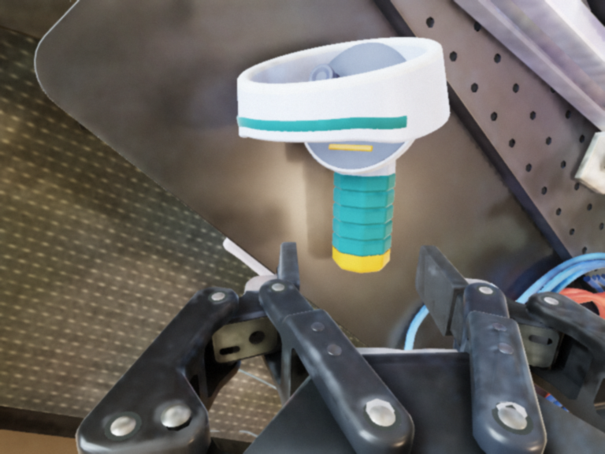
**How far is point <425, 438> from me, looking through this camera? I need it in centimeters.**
Approx. 7.4 cm

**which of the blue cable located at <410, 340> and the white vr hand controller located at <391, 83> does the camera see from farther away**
The blue cable

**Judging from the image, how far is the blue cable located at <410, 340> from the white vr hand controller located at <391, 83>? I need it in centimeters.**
Approx. 19.3 cm

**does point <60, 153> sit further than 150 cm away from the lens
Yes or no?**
No

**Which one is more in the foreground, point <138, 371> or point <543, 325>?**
Point <138, 371>

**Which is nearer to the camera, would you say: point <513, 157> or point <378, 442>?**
Point <378, 442>

